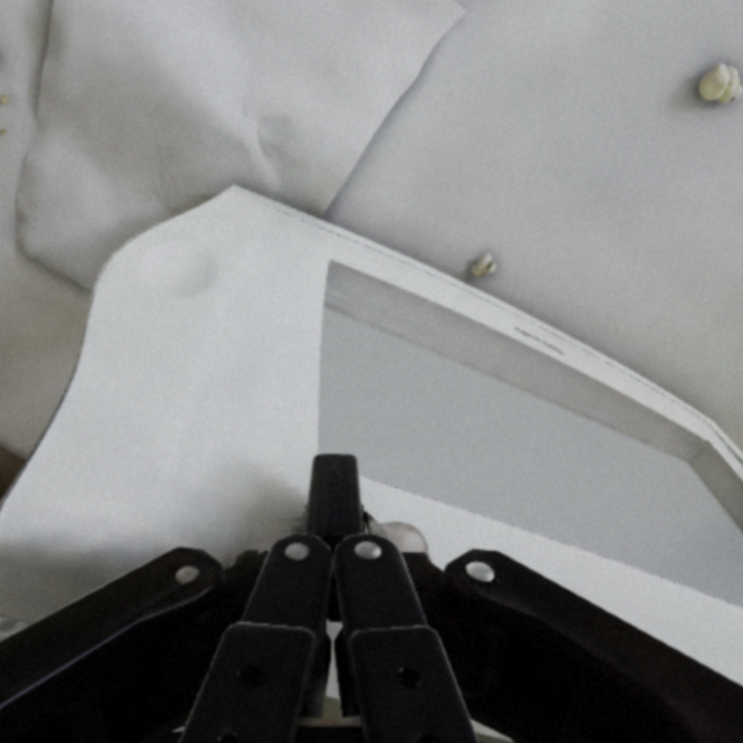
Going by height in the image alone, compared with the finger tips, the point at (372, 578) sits lower.
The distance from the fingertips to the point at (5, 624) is 27.0 centimetres.
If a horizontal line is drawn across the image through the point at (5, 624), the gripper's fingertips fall above it.
